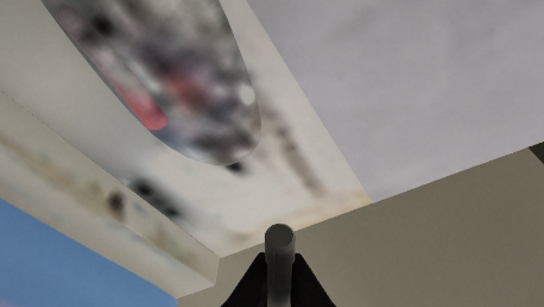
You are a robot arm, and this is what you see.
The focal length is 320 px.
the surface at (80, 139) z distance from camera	5.5 inches
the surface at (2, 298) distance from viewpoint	4.8 inches
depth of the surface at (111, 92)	4.9 inches
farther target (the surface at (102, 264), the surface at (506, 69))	the surface at (102, 264)
